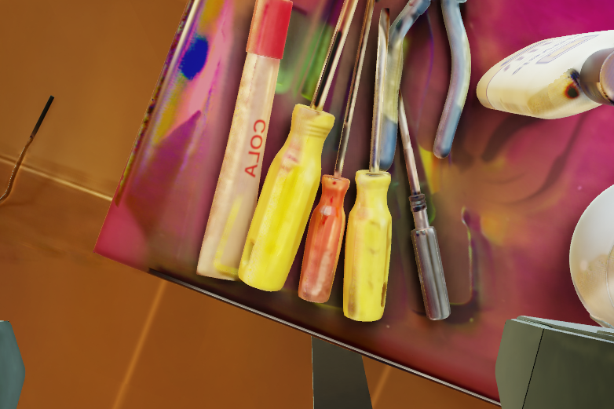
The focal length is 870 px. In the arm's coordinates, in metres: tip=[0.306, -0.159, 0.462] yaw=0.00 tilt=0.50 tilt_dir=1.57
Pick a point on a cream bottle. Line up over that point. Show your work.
Cream bottle: at (532, 85)
Going straight down, the gripper lands at: (292, 128)
Gap right in the image: about 0.112 m
Gap up in the image: about 0.027 m
Image right, in the arm's axes = (cos(yaw), sin(yaw)) = (cos(0.00), sin(0.00)) = (1.000, 0.000)
Image up, in the arm's axes = (-sin(yaw), cos(yaw)) = (0.000, 1.000)
Move = gap right * image right + gap up * image up = 0.112 * (1.000, 0.000) + 0.027 * (0.000, 1.000) = (0.112, 0.027) m
Goal = tip + move = (0.306, -0.159) + (0.112, 0.027) = (0.418, -0.132) m
Distance to move = sqrt(0.112^2 + 0.027^2) = 0.115 m
Lined up to begin with (within 0.02 m)? 0.115 >= 0.02, so no
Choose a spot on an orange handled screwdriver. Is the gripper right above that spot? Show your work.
Orange handled screwdriver: at (316, 284)
Going straight down, the gripper lands at: (292, 128)
Gap right in the image: about 0.014 m
Gap up in the image: about -0.095 m
Image right, in the arm's axes = (cos(yaw), sin(yaw)) = (cos(0.00), sin(0.00)) = (1.000, 0.000)
Image up, in the arm's axes = (-sin(yaw), cos(yaw)) = (0.000, 1.000)
Move = gap right * image right + gap up * image up = 0.014 * (1.000, 0.000) + (-0.095) * (0.000, 1.000) = (0.014, -0.095) m
Goal = tip + move = (0.306, -0.159) + (0.014, -0.095) = (0.320, -0.254) m
Distance to move = sqrt(0.014^2 + (-0.095)^2) = 0.096 m
Lined up (within 0.02 m)? 0.096 >= 0.02, so no
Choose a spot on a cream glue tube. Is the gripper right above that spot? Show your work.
Cream glue tube: at (232, 224)
Going straight down, the gripper lands at: (292, 128)
Gap right in the image: about -0.038 m
Gap up in the image: about -0.059 m
Image right, in the arm's axes = (cos(yaw), sin(yaw)) = (cos(0.00), sin(0.00)) = (1.000, 0.000)
Image up, in the arm's axes = (-sin(yaw), cos(yaw)) = (0.000, 1.000)
Move = gap right * image right + gap up * image up = -0.038 * (1.000, 0.000) + (-0.059) * (0.000, 1.000) = (-0.038, -0.059) m
Goal = tip + move = (0.306, -0.159) + (-0.038, -0.059) = (0.268, -0.218) m
Distance to move = sqrt((-0.038)^2 + (-0.059)^2) = 0.070 m
Lined up (within 0.02 m)? 0.070 >= 0.02, so no
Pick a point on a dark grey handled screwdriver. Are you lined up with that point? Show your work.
Dark grey handled screwdriver: at (438, 290)
Going straight down, the gripper lands at: (292, 128)
Gap right in the image: about 0.090 m
Gap up in the image: about -0.100 m
Image right, in the arm's axes = (cos(yaw), sin(yaw)) = (cos(0.00), sin(0.00)) = (1.000, 0.000)
Image up, in the arm's axes = (-sin(yaw), cos(yaw)) = (0.000, 1.000)
Move = gap right * image right + gap up * image up = 0.090 * (1.000, 0.000) + (-0.100) * (0.000, 1.000) = (0.090, -0.100) m
Goal = tip + move = (0.306, -0.159) + (0.090, -0.100) = (0.396, -0.259) m
Distance to move = sqrt(0.090^2 + (-0.100)^2) = 0.135 m
Lined up (within 0.02 m)? 0.135 >= 0.02, so no
